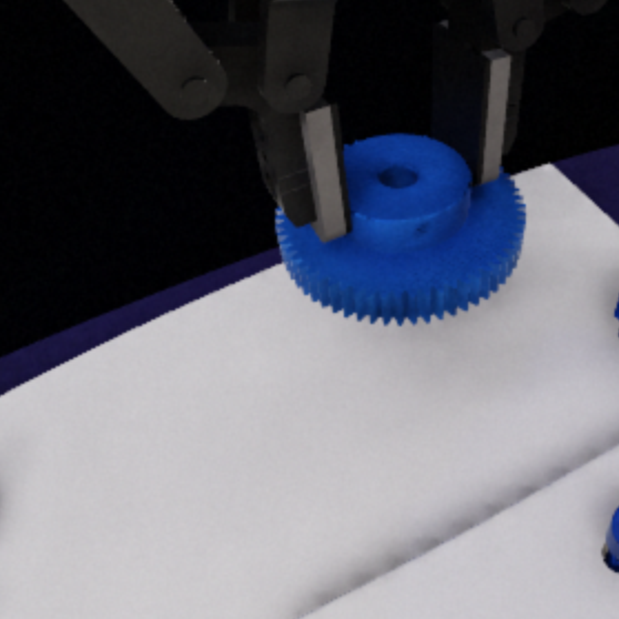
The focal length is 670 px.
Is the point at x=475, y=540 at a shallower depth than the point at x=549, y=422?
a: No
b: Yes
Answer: b
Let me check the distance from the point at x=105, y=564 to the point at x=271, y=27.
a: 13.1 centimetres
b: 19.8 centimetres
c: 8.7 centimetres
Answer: a
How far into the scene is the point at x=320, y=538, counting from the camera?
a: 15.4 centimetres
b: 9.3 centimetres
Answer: a
